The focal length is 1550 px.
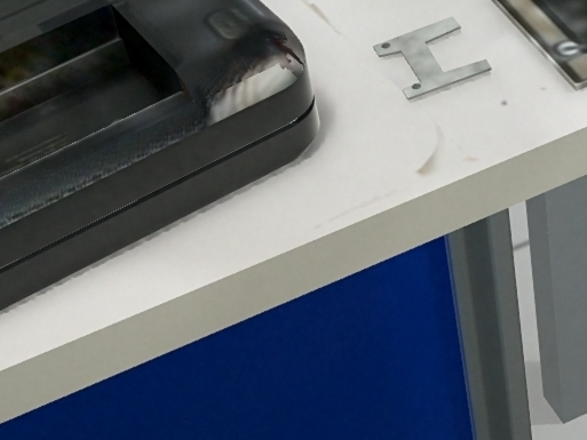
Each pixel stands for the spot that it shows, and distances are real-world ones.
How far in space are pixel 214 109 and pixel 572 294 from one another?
2.838ft

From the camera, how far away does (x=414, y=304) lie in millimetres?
1105

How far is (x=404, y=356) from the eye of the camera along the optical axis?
44.67 inches

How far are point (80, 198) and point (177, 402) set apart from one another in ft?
2.225

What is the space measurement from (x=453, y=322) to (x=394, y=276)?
8.1cm

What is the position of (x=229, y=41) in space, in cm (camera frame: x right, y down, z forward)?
(-1.8, -4.9, 42.4)

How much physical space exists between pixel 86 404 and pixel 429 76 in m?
0.632

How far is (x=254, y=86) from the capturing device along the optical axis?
420 millimetres

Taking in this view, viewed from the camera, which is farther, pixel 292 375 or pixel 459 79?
pixel 292 375

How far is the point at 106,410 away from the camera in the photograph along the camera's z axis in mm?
1052

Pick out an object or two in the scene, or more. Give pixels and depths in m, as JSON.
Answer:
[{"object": "small silver bracket", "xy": [422, 71], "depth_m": 0.459}]

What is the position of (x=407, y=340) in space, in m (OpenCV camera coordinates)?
(0.083, 0.087, 1.125)

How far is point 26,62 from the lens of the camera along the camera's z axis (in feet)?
1.459

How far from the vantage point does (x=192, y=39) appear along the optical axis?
428 mm

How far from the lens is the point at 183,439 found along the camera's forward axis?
1.098 m

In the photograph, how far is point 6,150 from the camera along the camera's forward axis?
437mm
